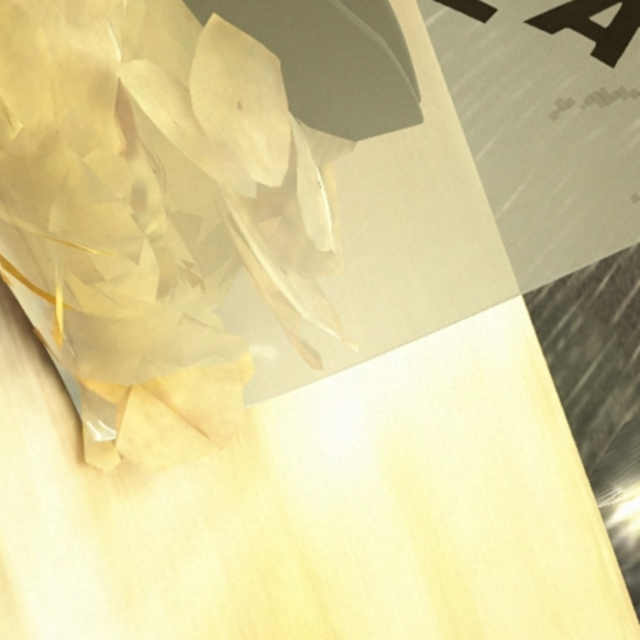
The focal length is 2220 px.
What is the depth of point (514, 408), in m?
0.64
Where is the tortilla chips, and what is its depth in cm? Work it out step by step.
Pixel: (188, 431)
Opposite edges: (164, 376), (176, 465)
Apparent size = sqrt((176 - 164)^2 + (465 - 376)^2) = 90 px
Real size: about 1.8 cm
Distance from the camera = focal length * real size / apparent size = 2220 * 1.8 / 90 = 44.4 cm
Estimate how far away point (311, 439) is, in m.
0.53
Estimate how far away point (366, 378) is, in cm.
56.8
